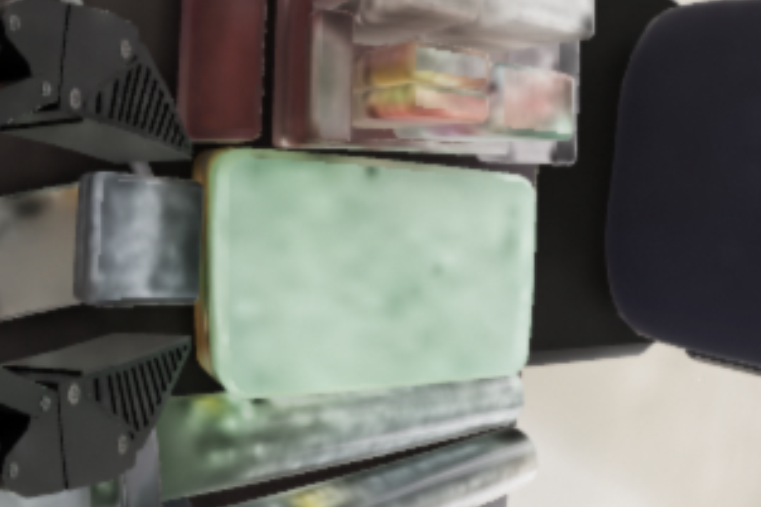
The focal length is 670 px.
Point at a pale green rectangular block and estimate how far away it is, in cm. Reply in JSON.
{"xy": [296, 324], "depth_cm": 22.9}
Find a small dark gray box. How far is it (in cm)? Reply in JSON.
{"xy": [142, 238], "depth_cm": 20.6}
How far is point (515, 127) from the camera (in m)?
0.218
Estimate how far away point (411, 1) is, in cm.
19.1
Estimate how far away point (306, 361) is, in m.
0.233
